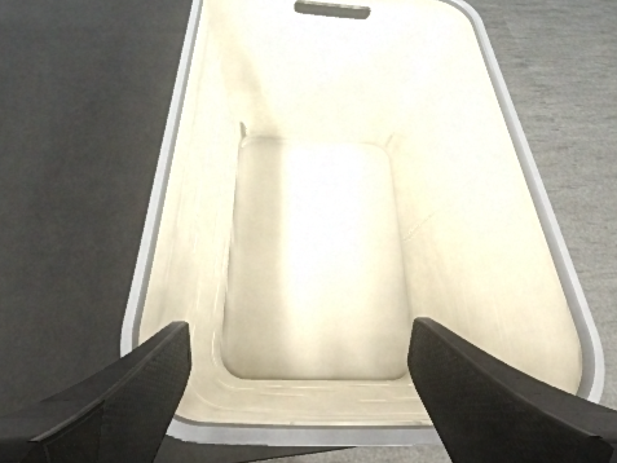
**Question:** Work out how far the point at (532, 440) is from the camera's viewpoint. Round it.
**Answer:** The point at (532, 440) sits about 7 cm away.

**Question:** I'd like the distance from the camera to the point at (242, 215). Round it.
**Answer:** It's about 41 cm away.

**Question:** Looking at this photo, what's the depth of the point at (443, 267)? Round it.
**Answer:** 31 cm, roughly.

